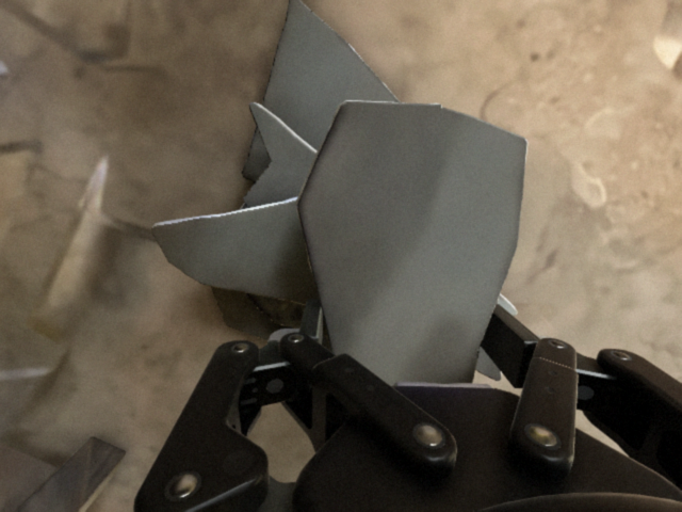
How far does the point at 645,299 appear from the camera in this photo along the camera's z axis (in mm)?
281

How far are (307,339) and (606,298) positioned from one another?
0.303 metres

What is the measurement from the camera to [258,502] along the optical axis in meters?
0.064

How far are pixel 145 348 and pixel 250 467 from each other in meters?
0.276

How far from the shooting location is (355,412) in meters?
0.079

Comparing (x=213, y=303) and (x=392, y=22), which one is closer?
(x=392, y=22)

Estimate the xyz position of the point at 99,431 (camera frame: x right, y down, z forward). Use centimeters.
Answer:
(-23.8, 17.3, 30.7)

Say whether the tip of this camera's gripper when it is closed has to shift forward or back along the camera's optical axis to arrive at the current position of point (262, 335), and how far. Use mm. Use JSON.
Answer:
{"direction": "forward", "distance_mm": 92}

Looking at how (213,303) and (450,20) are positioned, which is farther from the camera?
(213,303)

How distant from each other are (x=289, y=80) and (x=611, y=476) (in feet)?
0.795

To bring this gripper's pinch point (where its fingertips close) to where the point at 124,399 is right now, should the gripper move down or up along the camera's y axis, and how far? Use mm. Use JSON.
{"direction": "down", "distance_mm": 108}

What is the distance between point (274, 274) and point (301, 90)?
0.130 metres

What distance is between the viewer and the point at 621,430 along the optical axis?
10.5cm

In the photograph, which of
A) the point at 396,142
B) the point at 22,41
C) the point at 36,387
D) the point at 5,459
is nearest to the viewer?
the point at 396,142

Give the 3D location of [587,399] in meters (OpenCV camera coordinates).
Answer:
(0.087, 0.050, 0.109)

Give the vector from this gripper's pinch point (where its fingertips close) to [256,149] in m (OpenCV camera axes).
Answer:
(-0.092, -0.106, 0.054)

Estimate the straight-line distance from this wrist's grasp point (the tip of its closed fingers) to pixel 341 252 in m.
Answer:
0.057

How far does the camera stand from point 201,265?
185 mm

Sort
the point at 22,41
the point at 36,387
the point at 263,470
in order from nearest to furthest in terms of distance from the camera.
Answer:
the point at 263,470 < the point at 22,41 < the point at 36,387

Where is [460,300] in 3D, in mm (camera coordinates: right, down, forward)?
(54, 20, 141)

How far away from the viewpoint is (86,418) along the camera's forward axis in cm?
30.3

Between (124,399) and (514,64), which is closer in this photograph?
(514,64)

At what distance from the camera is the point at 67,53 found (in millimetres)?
225

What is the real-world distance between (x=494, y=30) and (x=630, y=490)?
27.2cm

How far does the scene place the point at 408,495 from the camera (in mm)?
62

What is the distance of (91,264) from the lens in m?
0.264

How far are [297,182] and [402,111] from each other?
0.087 m
